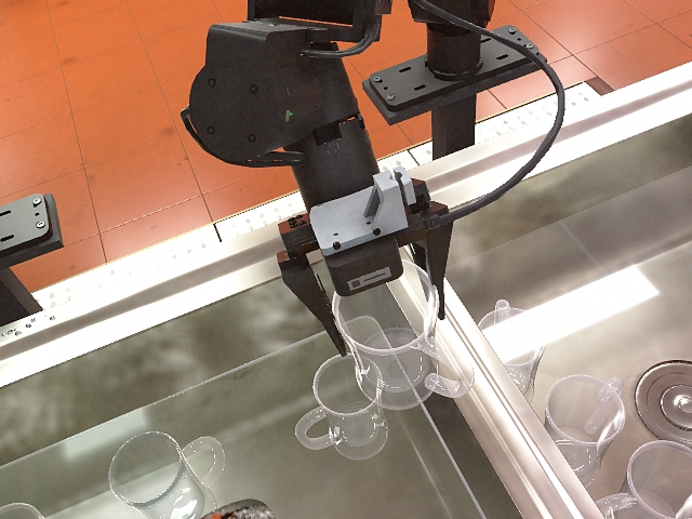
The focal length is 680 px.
If you measured straight from the clear mug located at (396,341) to the sink basin located at (237,333) with a ruler, what would you get? Answer in a sentence. The Euclidean distance from the clear mug located at (396,341) to the sink basin located at (237,333) measures 20.8 cm.
Tell me the distance between the camera and the clear mug located at (396,341). Answer in a sentence. Along the camera's viewing axis, the clear mug located at (396,341) is 57.1 cm out.
Checking: how far is point (291,319) from my camera right now? Answer in a sentence. Point (291,319) has a depth from the camera of 72.9 cm.
